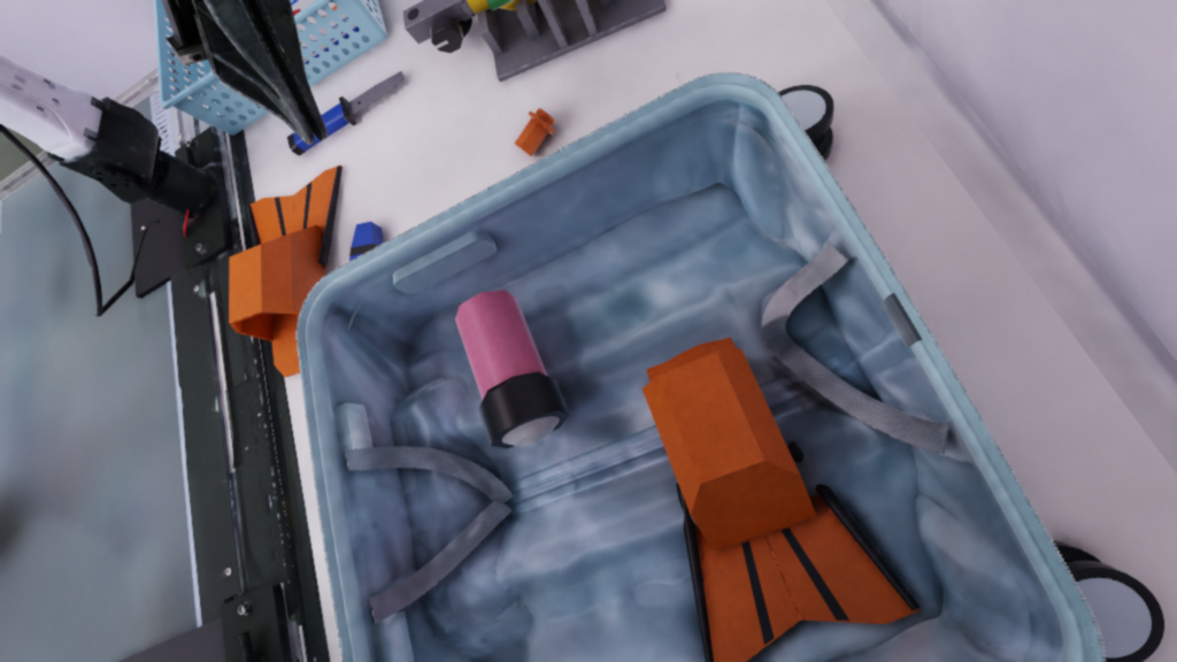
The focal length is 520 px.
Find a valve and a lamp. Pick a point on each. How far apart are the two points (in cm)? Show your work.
Valve: at (436, 27), depth ≈ 55.7 cm
Lamp: at (516, 384), depth ≈ 40.7 cm
Offset in the image plane ≈ 38.2 cm
Depth offset = 55.7 - 40.7 = 15.0 cm
Distance = √(offset in the image plane² + depth offset²) = √(38.2² + 15.0²) = 41.0 cm
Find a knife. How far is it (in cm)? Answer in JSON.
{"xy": [337, 114], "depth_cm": 64.2}
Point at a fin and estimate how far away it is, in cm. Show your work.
Location: (753, 480)
Opposite edges: (734, 343), (808, 620)
Apparent size = √((808 - 734)² + (620 - 343)²) = 287 px
True size ≈ 19.9 cm
Depth = focal length × true size / apparent size = 520 × 19.9 / 287 = 36.1 cm
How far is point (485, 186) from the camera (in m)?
0.568
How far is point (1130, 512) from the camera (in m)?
0.340
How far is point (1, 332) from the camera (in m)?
0.791
